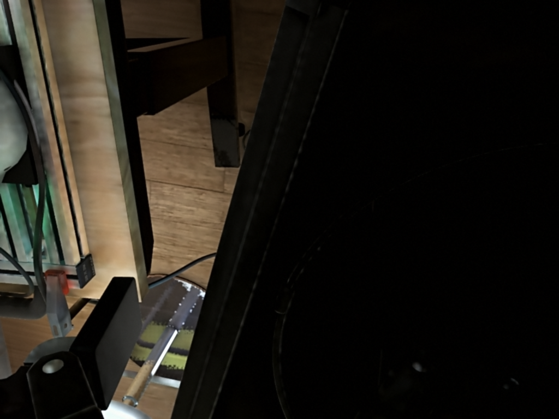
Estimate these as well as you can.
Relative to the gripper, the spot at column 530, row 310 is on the right.
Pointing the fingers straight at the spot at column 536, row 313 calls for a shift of 12.3cm to the right and 3.3cm down.
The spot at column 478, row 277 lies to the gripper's right.
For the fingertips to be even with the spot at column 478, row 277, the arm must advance 5.0cm.
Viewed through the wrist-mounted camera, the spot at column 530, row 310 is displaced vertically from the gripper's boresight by 3.4cm down.
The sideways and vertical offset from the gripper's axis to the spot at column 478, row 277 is 10.5cm to the right and 2.8cm down.
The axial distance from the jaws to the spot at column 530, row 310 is 3.2cm.
